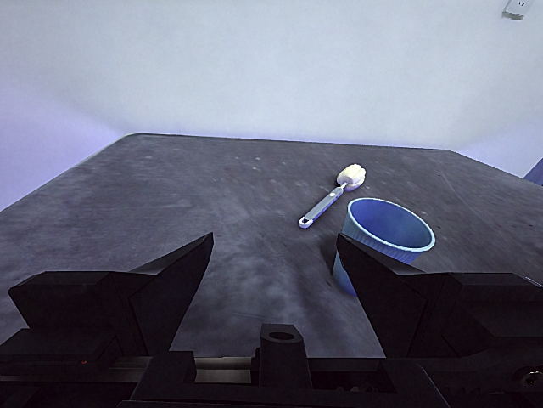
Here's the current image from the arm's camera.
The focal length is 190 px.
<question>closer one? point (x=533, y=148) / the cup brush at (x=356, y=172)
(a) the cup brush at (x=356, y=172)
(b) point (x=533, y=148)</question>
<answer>(a)</answer>
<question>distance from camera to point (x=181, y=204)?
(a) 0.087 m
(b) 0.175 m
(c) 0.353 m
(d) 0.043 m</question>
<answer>(c)</answer>
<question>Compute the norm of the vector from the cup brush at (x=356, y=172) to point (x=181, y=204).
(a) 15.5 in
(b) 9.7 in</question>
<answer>(a)</answer>
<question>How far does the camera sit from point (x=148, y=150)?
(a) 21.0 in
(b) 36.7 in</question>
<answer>(a)</answer>
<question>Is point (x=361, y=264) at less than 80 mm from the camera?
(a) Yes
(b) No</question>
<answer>(b)</answer>
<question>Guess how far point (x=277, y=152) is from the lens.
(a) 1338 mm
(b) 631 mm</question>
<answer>(b)</answer>
